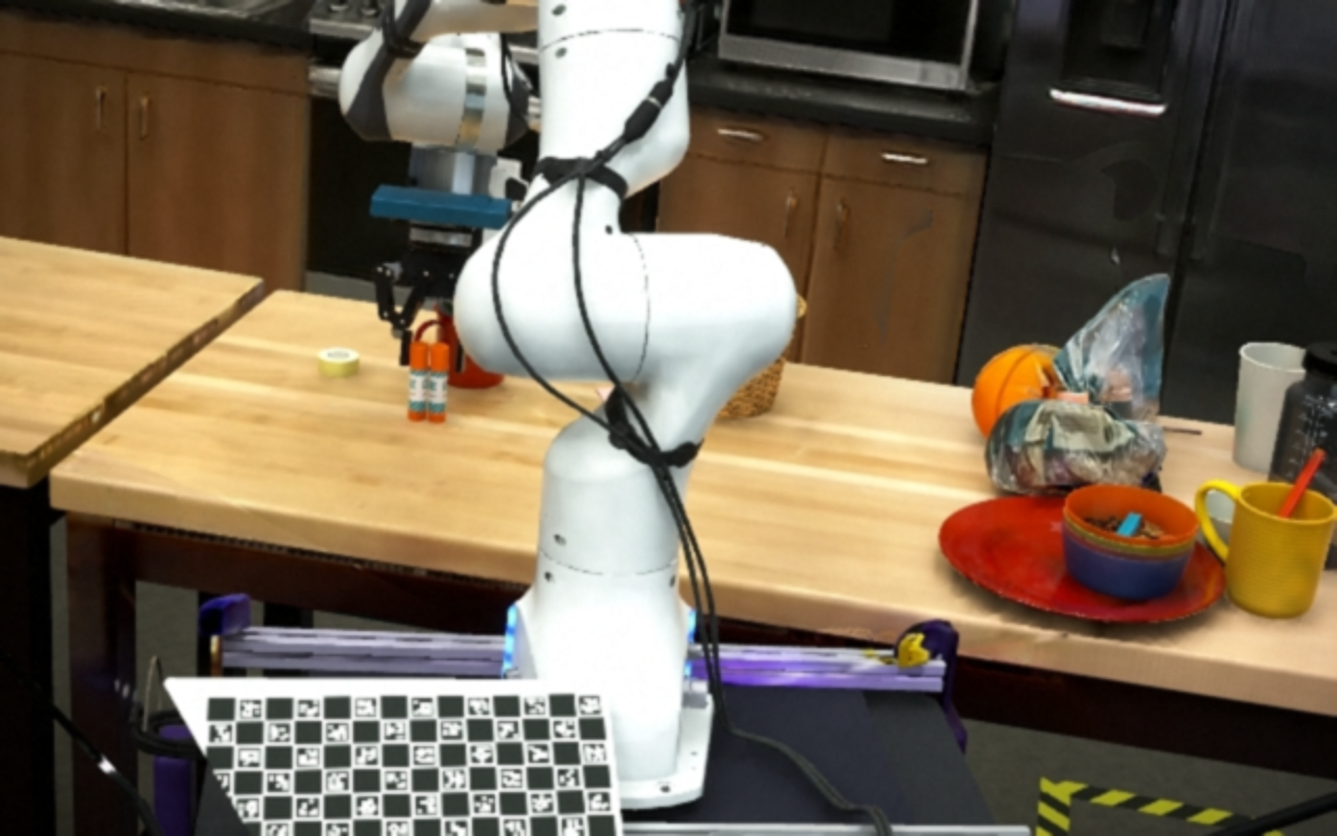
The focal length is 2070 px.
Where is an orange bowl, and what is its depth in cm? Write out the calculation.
Location: (1185, 527)
Opposite edges: (1065, 504), (1196, 526)
Size in the image = sqrt((1196 - 1065)^2 + (526 - 504)^2) = 133 px
True size ≈ 11.9 cm
Distance from the camera = focal length * true size / size in the image = 2070 * 11.9 / 133 = 185.2 cm
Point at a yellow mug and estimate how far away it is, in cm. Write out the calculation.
Location: (1269, 544)
Opposite edges: (1240, 609), (1271, 483)
Size in the image = sqrt((1271 - 1240)^2 + (609 - 483)^2) = 130 px
True size ≈ 12.4 cm
Distance from the camera = focal length * true size / size in the image = 2070 * 12.4 / 130 = 197.4 cm
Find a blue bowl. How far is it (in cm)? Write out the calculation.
Location: (1112, 571)
Opposite edges: (1063, 556), (1182, 576)
Size in the image = sqrt((1182 - 1063)^2 + (576 - 556)^2) = 121 px
True size ≈ 10.6 cm
Distance from the camera = focal length * true size / size in the image = 2070 * 10.6 / 121 = 181.3 cm
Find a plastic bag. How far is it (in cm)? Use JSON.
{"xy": [1095, 423], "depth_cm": 202.1}
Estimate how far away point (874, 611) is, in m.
1.84
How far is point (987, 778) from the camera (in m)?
3.48
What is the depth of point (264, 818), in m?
1.40
